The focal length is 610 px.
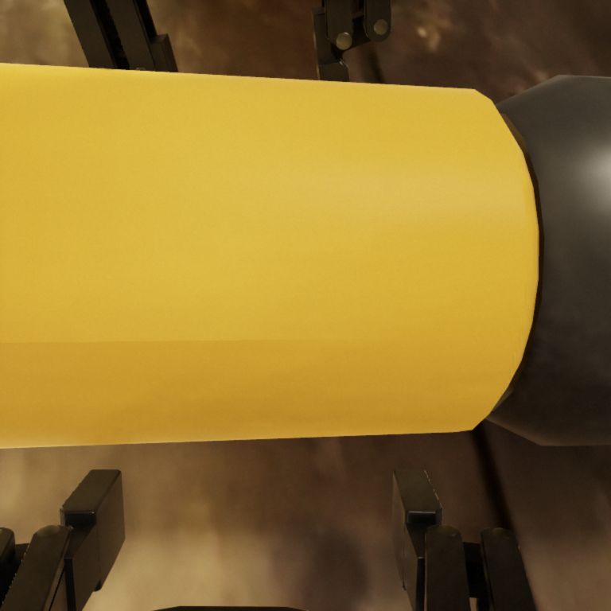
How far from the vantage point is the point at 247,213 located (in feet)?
0.34

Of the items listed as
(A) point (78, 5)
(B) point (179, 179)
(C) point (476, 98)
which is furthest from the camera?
(A) point (78, 5)

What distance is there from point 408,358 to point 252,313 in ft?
0.10

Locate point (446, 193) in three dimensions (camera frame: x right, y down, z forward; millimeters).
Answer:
(25, -20, 108)

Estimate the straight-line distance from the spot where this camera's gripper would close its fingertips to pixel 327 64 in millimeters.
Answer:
115

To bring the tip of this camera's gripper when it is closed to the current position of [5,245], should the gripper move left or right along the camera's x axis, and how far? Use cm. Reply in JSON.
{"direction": "left", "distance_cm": 3.7}

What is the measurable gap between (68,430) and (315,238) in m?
0.06

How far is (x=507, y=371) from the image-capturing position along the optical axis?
0.12 meters

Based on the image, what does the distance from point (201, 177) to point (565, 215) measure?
6.6 centimetres

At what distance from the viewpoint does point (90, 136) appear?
0.10 meters

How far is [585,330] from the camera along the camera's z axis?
0.11m

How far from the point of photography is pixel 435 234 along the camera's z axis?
107 millimetres

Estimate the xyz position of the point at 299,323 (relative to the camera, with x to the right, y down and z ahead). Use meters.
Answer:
(-0.001, 0.003, 0.106)

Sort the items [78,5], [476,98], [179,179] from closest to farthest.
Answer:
[179,179] → [476,98] → [78,5]

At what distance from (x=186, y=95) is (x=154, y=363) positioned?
5.0 centimetres

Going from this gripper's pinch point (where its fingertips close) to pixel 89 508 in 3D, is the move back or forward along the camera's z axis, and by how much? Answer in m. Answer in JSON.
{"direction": "back", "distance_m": 0.019}

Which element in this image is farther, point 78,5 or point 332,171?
point 78,5

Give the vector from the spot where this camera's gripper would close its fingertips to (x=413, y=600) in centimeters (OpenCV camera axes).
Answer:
(3.2, 0.9, -2.7)

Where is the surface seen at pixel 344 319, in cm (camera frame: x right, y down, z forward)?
(0.7, 0.2, 10.7)

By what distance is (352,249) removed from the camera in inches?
4.14

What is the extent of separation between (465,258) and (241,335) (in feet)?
0.14

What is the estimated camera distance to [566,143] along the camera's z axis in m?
0.12

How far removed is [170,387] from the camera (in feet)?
0.36

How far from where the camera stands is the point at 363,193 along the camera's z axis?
0.11 m

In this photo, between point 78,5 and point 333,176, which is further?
point 78,5

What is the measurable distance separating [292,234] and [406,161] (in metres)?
0.03

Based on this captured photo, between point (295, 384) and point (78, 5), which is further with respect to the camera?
point (78, 5)
